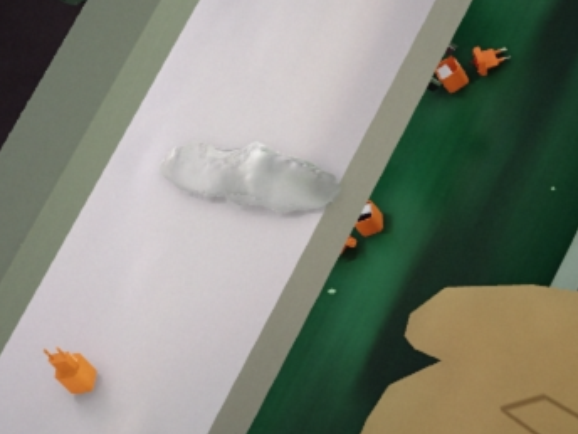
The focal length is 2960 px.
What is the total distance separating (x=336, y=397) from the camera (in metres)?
3.899

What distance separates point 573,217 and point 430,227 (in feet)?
0.706

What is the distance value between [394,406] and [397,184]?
0.456m

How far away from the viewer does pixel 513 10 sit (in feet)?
13.597

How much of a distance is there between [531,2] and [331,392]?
0.644 m

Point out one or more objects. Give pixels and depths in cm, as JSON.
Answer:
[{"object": "small orange box", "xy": [451, 66], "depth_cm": 411.7}, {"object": "orange adapter", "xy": [71, 377], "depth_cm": 343.5}]

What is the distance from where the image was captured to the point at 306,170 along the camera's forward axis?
3.469 metres

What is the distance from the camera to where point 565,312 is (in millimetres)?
3656

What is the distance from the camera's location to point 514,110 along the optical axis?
13.238ft

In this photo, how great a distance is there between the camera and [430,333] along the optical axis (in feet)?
12.282

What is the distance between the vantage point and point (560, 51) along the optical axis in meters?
4.056

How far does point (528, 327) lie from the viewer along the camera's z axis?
3.670 m

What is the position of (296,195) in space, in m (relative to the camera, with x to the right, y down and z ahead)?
(0.009, -0.025, 3.453)

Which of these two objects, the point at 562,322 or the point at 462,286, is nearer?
the point at 562,322

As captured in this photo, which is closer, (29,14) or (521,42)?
(521,42)

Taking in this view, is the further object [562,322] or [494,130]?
[494,130]

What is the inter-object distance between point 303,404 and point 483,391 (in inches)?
13.85

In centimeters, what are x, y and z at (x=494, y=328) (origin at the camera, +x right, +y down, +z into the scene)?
(25.7, 14.0, 369.6)
